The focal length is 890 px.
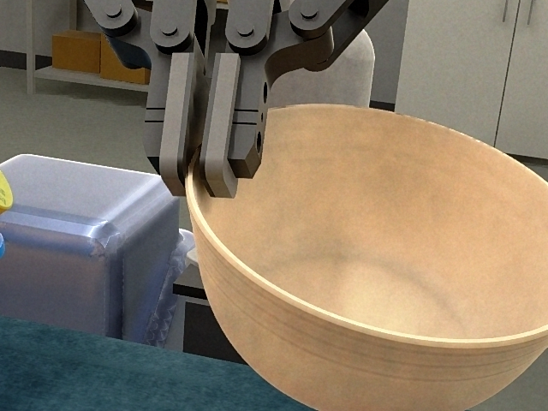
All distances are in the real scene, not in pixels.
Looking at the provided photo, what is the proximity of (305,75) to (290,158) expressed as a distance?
0.389 m

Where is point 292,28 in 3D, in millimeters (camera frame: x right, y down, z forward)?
(5, -51, 257)

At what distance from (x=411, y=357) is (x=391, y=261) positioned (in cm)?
10.2

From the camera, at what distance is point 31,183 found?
896mm

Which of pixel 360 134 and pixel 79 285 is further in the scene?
pixel 79 285

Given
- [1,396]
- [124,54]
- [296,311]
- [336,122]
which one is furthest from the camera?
[1,396]

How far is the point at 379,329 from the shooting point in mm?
204

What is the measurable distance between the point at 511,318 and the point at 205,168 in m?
0.108

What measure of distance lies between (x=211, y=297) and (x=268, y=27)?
79 mm

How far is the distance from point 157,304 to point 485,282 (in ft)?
2.202

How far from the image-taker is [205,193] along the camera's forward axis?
26.2 cm

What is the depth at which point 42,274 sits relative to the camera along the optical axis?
2.698 feet

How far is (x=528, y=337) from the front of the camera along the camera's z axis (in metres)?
0.212

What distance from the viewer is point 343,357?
213 millimetres

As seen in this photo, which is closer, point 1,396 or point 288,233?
point 288,233

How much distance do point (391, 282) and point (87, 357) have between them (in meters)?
0.393

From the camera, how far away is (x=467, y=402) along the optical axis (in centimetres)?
23.2

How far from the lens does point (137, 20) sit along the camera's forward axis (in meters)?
0.266

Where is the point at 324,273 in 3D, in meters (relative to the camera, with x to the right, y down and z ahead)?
(0.017, 0.023, 0.302)

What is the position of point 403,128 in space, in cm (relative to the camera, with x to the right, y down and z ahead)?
(4.4, -2.6, 30.2)

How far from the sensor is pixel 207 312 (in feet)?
2.448

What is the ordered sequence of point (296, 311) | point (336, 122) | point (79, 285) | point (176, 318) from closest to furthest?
point (296, 311), point (336, 122), point (79, 285), point (176, 318)

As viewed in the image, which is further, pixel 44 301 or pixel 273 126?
pixel 44 301
